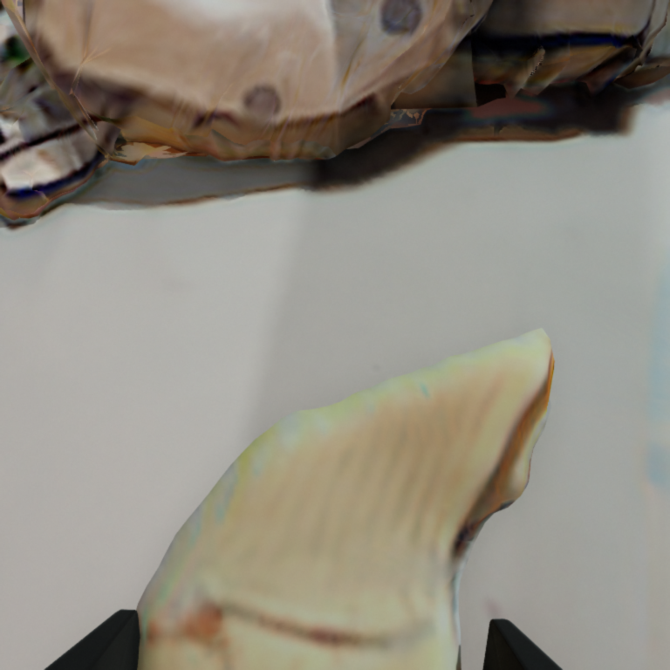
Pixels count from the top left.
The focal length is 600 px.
Prompt: What's nearer the camera in this picture, point (289, 584) or point (169, 89)? Answer in a sentence.
Response: The closer one is point (289, 584).

Prompt: point (529, 368) vs point (360, 115), which is further away
Answer in a sentence.
Response: That's point (360, 115).

Prompt: What depth does the camera see point (308, 96) at? Round it. Answer in a sentence.
Response: It's roughly 19 cm from the lens.

Prompt: Camera-to-point (470, 62) range? Round it. Answer in a sentence.
Response: The camera is 21 cm from point (470, 62).

Prompt: What's the range from the camera to point (73, 117)? Round it. Tell me briefly.
Response: Looks like 20 cm.

Prompt: need distance point (529, 368) to point (470, 62)
Round it. Tell me briefly.
Response: Approximately 15 cm.

Prompt: How far apart, point to point, are point (289, 584) and point (308, 96)? Round it. Tell me briefly.
Response: approx 14 cm

